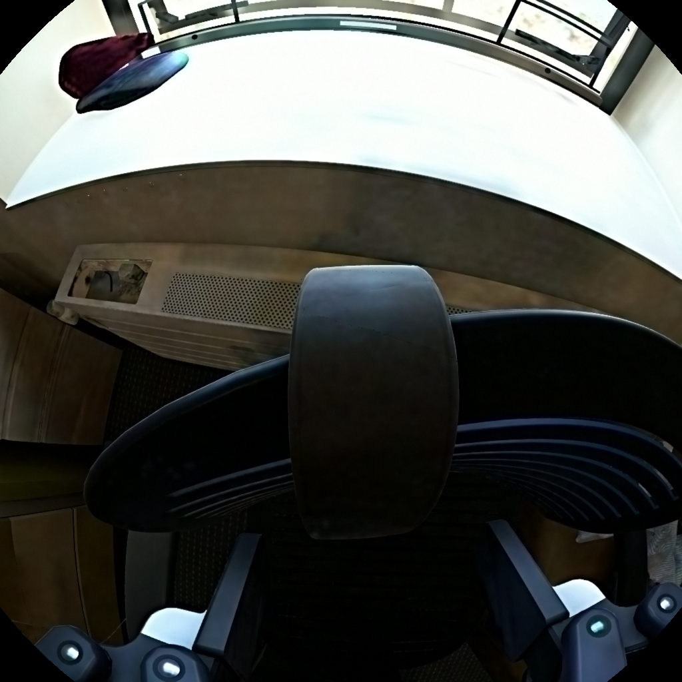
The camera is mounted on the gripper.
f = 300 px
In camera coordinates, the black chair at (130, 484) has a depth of 74 millimetres.
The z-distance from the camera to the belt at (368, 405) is 60 millimetres.
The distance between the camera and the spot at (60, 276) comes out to 570 millimetres.
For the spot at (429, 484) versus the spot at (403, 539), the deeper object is the spot at (403, 539).
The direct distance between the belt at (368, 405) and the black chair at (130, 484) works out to 84 millimetres.
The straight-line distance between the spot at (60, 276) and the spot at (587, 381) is 1037 millimetres.
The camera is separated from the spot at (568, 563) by 387 millimetres.
